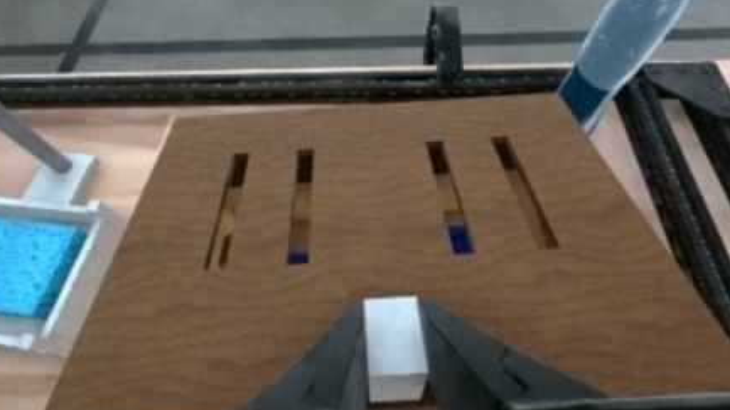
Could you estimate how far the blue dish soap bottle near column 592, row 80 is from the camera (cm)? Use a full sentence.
The blue dish soap bottle near column 592, row 80 appears at a camera distance of 22.5 cm.
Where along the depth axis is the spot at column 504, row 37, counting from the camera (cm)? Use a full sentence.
Looking through the camera, the spot at column 504, row 37 is about 161.6 cm away.
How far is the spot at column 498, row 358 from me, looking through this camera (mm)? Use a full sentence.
The spot at column 498, row 358 sits 68 mm from the camera.
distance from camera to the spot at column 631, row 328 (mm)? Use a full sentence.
From the viewpoint of this photo, the spot at column 631, row 328 is 115 mm away.
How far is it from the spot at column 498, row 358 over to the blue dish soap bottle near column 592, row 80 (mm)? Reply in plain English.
Straight-line distance, the spot at column 498, row 358 to the blue dish soap bottle near column 592, row 80: 213 mm.
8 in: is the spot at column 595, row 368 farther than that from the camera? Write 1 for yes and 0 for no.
0
